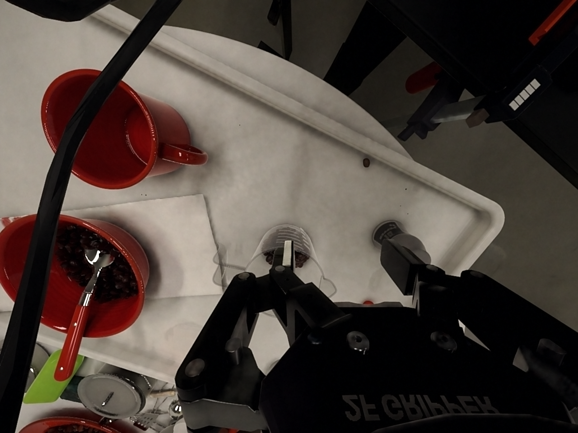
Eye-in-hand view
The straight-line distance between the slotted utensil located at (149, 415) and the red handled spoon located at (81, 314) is 28.4 centimetres.
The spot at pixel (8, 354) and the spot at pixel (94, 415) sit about 59.6 centimetres from each other.
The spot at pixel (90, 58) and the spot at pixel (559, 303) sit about 203.5 centimetres from each other.
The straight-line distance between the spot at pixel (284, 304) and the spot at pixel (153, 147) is 16.1 centimetres.
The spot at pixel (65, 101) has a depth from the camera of 17.5 centimetres.
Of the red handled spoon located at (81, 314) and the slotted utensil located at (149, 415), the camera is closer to the red handled spoon.
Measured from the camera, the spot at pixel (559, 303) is 116.8 centimetres away.
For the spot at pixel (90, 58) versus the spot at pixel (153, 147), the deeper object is the spot at pixel (90, 58).
